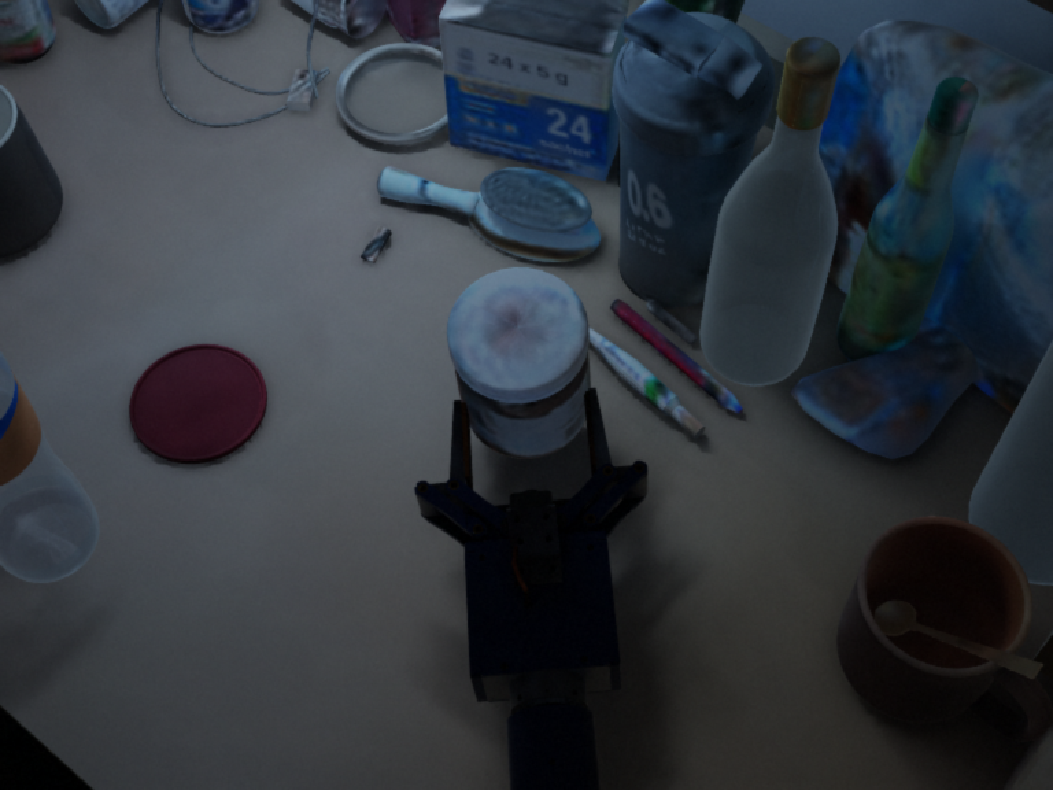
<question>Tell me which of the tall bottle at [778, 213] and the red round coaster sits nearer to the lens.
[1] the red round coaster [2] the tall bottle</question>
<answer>2</answer>
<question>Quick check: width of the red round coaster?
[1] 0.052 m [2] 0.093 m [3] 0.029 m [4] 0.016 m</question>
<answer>2</answer>
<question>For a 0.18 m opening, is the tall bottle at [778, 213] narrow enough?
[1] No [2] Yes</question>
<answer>2</answer>
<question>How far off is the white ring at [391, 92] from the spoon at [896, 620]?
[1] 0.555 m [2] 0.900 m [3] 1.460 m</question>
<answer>1</answer>
